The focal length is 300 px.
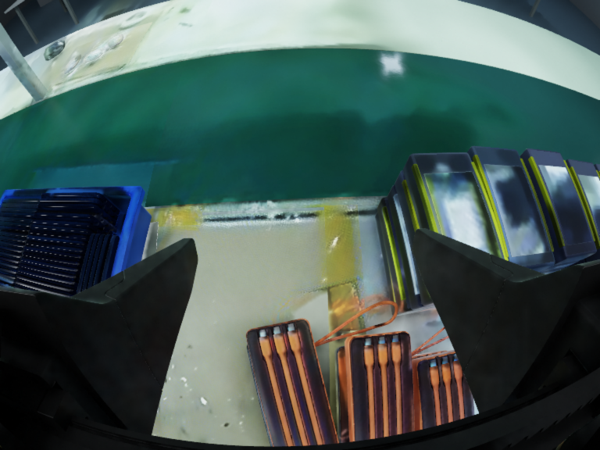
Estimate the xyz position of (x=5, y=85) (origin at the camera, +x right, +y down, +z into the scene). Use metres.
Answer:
(-1.194, -0.565, 0.669)

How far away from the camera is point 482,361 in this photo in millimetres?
69

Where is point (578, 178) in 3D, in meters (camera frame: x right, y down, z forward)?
(0.364, -0.061, 0.262)

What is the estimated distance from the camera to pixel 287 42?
58.7 cm

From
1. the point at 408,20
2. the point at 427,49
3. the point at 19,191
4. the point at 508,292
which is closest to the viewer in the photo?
the point at 508,292

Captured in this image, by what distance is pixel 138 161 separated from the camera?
0.463 m

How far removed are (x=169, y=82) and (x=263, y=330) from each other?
549 mm

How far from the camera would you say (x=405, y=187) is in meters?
0.291

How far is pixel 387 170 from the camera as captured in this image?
0.445 m

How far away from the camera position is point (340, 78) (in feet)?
1.750

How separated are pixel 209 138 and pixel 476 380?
496 millimetres

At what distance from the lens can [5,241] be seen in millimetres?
326

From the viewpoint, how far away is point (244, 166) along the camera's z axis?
1.481ft

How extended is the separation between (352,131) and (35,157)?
2.340 ft

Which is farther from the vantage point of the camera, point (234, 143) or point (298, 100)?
point (298, 100)

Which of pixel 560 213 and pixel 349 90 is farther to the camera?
pixel 349 90

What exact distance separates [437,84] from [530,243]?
44.3cm
